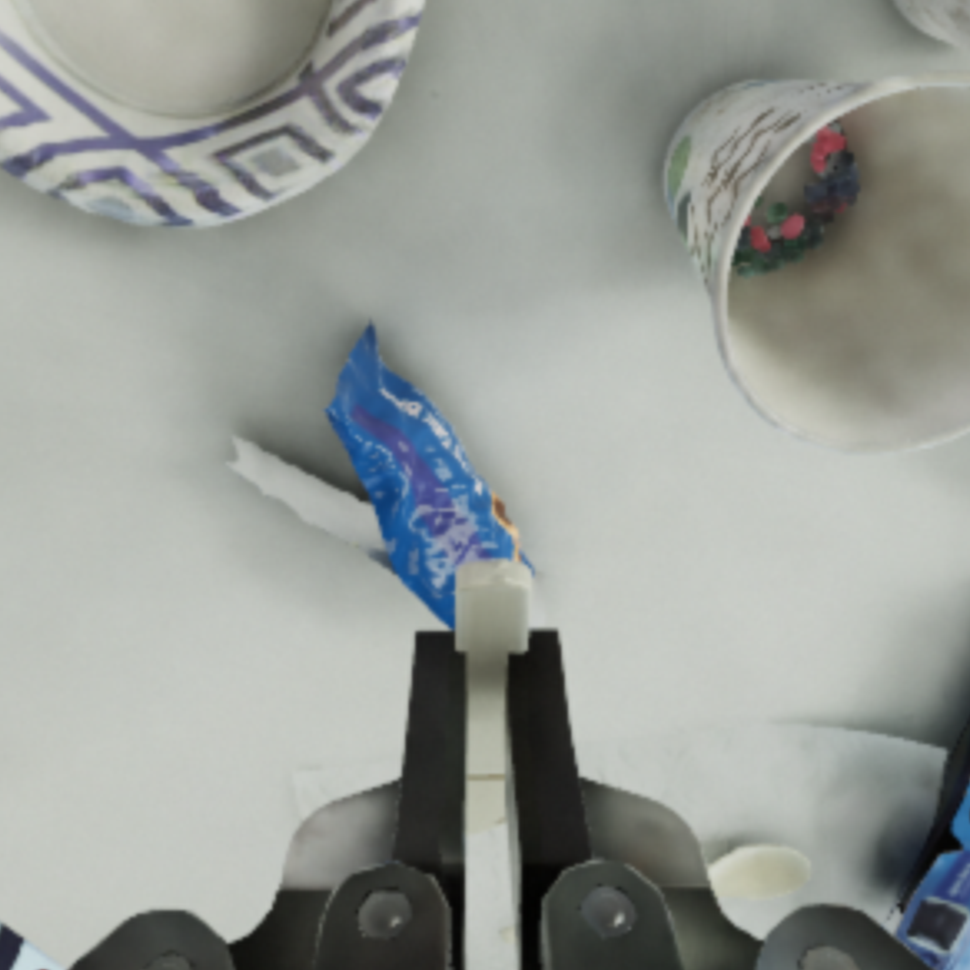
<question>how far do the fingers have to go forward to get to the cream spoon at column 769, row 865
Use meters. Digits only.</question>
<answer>0.205</answer>
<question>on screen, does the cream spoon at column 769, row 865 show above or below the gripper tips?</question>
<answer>Below.</answer>
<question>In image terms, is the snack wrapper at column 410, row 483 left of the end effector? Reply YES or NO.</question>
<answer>YES.</answer>
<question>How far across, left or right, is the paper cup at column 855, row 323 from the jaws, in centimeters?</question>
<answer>right: 10.8</answer>
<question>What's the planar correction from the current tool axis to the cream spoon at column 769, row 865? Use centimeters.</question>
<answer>right: 13.5, down: 29.3</answer>
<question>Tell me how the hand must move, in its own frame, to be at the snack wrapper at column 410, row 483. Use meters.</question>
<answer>left: 0.022, down: 0.065, forward: 0.164</answer>
